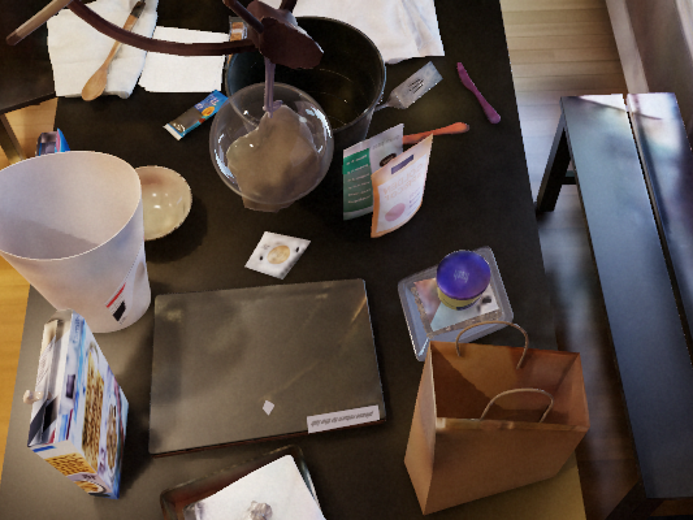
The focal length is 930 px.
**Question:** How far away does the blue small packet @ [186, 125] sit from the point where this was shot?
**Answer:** about 6.2 feet

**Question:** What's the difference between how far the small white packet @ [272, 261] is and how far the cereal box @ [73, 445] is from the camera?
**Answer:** about 1.5 feet

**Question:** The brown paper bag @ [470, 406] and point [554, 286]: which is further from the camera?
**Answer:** point [554, 286]

